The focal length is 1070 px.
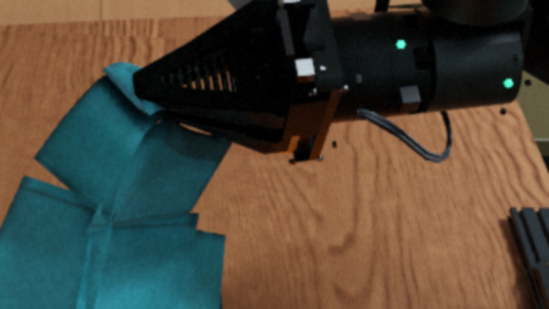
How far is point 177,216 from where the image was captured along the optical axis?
25.06 inches

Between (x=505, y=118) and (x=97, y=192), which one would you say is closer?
(x=97, y=192)

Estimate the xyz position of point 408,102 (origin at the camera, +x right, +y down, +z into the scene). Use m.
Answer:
(0.069, -0.027, 0.552)

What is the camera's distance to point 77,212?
59.2 centimetres

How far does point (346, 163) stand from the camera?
126.4 centimetres

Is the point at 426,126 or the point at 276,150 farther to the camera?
the point at 426,126

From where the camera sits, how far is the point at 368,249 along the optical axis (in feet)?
3.771

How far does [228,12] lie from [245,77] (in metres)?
0.964

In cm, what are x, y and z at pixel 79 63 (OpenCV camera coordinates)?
(-25.4, -11.8, 138.4)

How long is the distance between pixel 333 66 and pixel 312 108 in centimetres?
2.6

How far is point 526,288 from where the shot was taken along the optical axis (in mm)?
1123

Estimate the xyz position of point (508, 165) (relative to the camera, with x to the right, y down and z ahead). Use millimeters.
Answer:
(281, 13, 1287)

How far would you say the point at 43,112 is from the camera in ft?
4.248

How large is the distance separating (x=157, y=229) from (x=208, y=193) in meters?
0.573

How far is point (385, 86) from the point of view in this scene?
55.3cm

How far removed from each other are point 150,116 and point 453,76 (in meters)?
0.160

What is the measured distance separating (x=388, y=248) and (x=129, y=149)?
0.637 meters

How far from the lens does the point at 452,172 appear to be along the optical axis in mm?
1267

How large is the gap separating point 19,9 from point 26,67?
0.110 meters

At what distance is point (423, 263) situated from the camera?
1139mm

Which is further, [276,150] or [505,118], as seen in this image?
[505,118]
